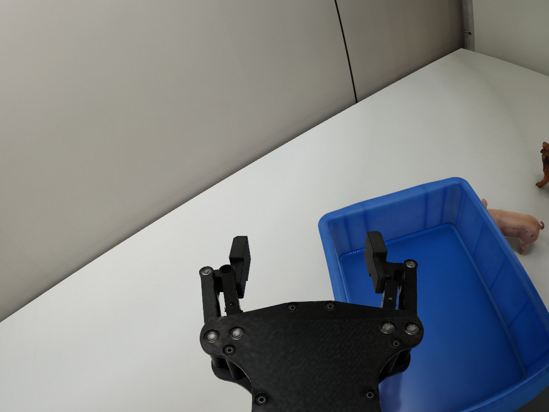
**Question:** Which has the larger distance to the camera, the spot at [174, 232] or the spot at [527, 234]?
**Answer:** Looks like the spot at [174, 232].

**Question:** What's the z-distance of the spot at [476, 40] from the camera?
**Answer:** About 654 mm.

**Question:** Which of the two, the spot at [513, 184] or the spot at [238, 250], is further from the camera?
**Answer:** The spot at [513, 184] sits farther back.

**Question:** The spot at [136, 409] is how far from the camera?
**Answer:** Maybe 303 mm.

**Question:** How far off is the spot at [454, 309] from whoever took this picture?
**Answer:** 287 mm, roughly.

